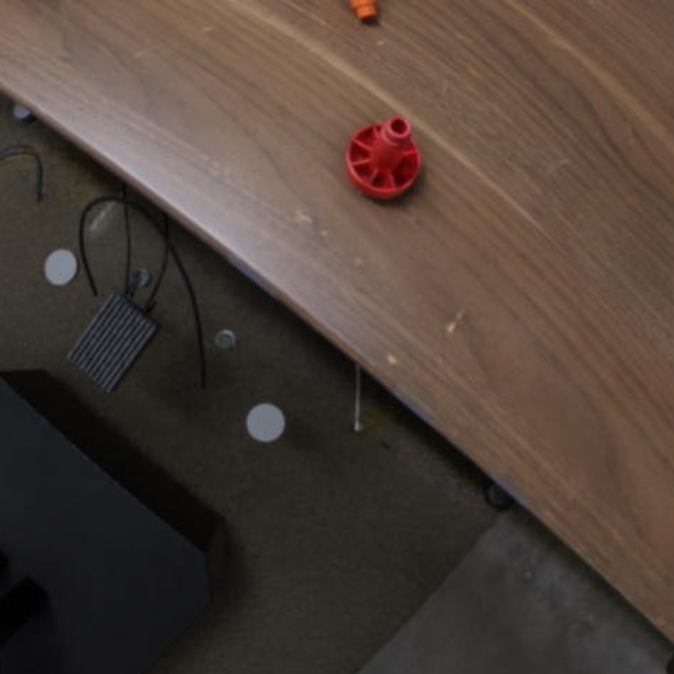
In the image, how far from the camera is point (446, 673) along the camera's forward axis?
2.814 ft

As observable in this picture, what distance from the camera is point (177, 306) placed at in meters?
1.098

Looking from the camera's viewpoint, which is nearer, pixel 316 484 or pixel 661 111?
pixel 661 111

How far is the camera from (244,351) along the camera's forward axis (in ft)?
3.628

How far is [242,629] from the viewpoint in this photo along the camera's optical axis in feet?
3.544

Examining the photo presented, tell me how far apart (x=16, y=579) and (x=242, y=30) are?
3.152ft

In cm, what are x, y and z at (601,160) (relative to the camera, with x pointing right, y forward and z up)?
(14.4, 26.8, 9.8)

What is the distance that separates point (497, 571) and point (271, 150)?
978 mm

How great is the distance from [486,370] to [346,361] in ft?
2.849

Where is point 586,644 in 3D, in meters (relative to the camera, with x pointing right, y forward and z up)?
(0.372, 0.649, -0.427)

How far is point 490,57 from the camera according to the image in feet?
0.870

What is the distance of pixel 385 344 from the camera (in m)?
0.253

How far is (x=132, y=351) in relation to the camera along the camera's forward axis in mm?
752

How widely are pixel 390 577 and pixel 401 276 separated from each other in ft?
3.349

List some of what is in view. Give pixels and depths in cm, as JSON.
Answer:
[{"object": "red toy", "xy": [387, 162], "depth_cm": 23.0}]

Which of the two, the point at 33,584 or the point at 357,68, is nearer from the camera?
the point at 357,68

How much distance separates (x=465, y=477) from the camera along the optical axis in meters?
1.136

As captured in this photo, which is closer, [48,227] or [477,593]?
[477,593]
